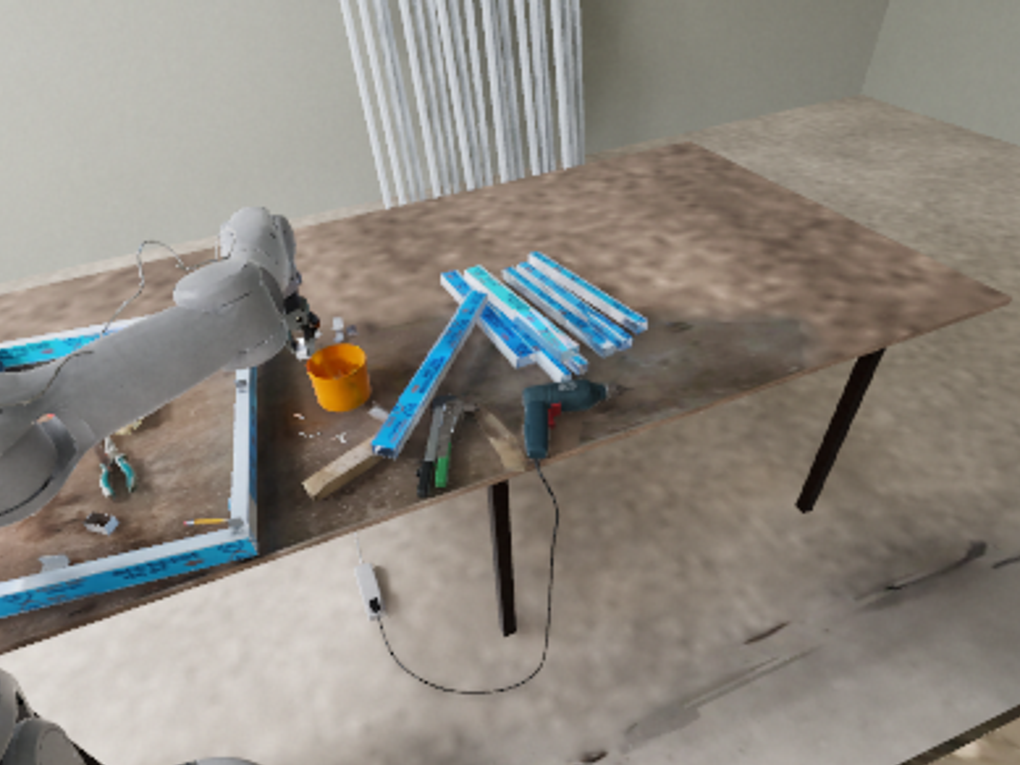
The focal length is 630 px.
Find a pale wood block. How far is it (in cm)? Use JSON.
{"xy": [331, 483], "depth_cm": 110.1}
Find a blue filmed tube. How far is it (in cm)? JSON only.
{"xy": [638, 326], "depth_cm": 143.1}
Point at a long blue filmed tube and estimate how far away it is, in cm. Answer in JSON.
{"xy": [465, 315], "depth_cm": 141.7}
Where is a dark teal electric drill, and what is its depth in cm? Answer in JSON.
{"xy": [538, 407], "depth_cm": 118.2}
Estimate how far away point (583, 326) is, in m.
1.402
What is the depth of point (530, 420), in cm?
116.3
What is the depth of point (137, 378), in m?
0.645
